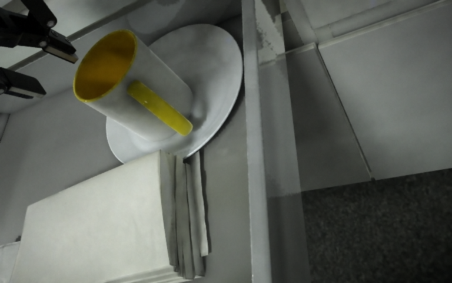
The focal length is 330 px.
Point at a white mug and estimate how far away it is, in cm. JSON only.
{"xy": [147, 99], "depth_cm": 28.5}
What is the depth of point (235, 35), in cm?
39.0
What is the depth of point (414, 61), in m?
0.421
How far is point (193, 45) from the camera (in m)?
0.410
